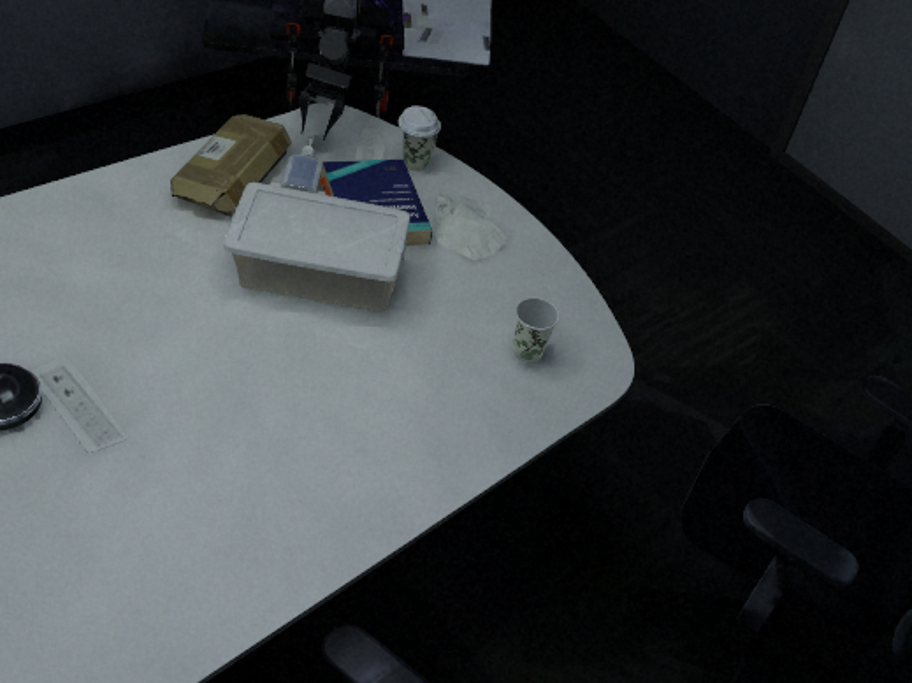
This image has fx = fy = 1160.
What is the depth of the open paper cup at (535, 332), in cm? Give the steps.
Real span: about 12.6 cm
Opposite edges: (534, 361), (537, 298)
Span in the image = sqrt((537 - 534)^2 + (361 - 298)^2) = 63 px
Depth = focal length * real span / span in the image = 1160 * 12.6 / 63 = 232.0 cm
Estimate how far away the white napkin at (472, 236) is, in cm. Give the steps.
Real span: about 12.7 cm
Opposite edges: (446, 223), (497, 249)
Span in the image = sqrt((497 - 446)^2 + (249 - 223)^2) = 57 px
Depth = focal length * real span / span in the image = 1160 * 12.7 / 57 = 258.5 cm
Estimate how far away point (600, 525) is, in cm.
301.3
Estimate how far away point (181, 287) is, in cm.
227.4
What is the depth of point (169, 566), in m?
1.87
